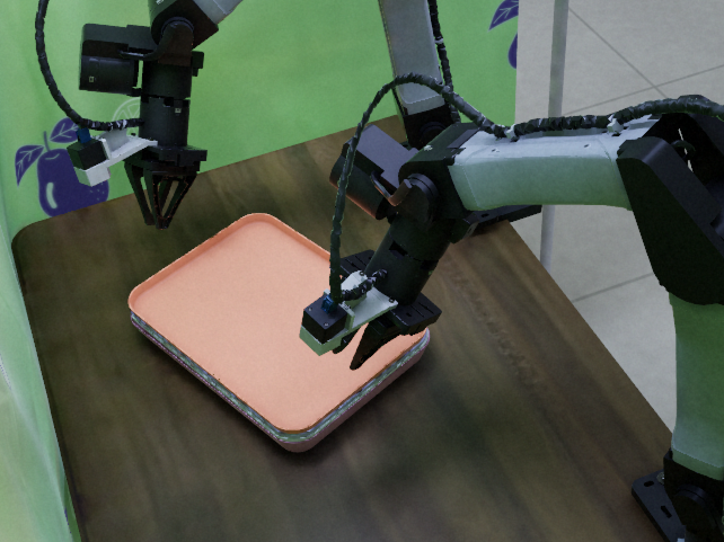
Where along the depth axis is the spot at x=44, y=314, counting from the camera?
The distance between the lens and the spot at x=44, y=314 is 1.34 m.
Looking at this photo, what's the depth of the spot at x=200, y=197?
Seen from the camera, the spot at x=200, y=197 lies at a depth of 1.49 m.
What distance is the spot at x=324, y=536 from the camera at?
In this image, the depth of the spot at x=324, y=536 is roughly 1.08 m.
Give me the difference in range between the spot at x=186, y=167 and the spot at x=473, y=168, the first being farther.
The extra depth of the spot at x=186, y=167 over the spot at x=473, y=168 is 0.37 m.
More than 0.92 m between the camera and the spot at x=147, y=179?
yes
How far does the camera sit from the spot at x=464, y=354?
The camera sees the spot at x=464, y=354 at a depth of 1.24 m.
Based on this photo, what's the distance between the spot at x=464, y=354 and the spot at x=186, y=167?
Straight-line distance, the spot at x=464, y=354 to the spot at x=186, y=167: 0.39 m.
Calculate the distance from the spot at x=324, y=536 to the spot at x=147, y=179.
The actual distance between the spot at x=324, y=536 and the spot at x=147, y=179 is close to 0.46 m.
